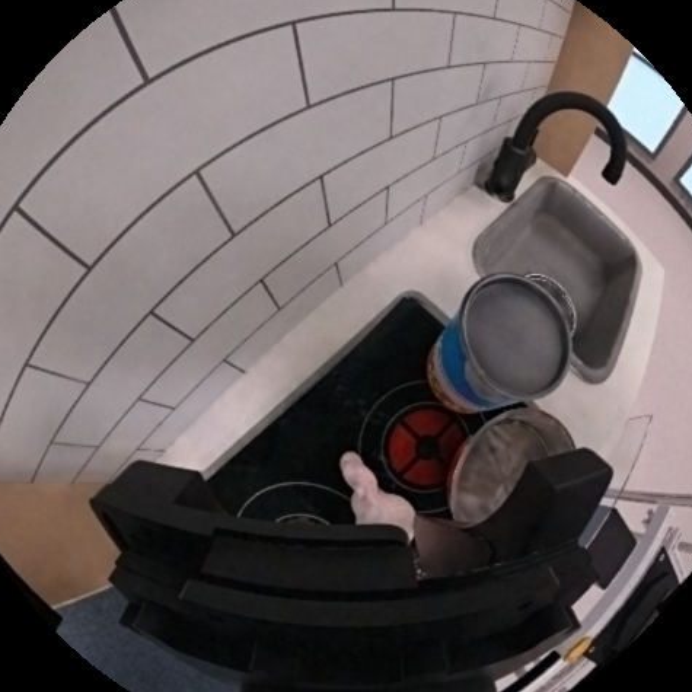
### How far is it from the spot at pixel <346, 40> over to the spot at pixel <356, 204>?
[A] 3.8 inches
[B] 7.3 inches
A

### How far apart are the spot at pixel <538, 111> and the spot at pixel <312, 303> in real space, point to point?
[A] 6.9 inches
[B] 10.1 inches
B

### Which one's further back, the spot at pixel <238, 379> or the spot at pixel <356, 204>?
[A] the spot at pixel <356, 204>
[B] the spot at pixel <238, 379>
B

### Estimate the camera's range to the spot at pixel <538, 111>.
[A] 3.7 inches
[B] 5.5 inches
[C] 1.7 inches
[D] 2.5 inches
B

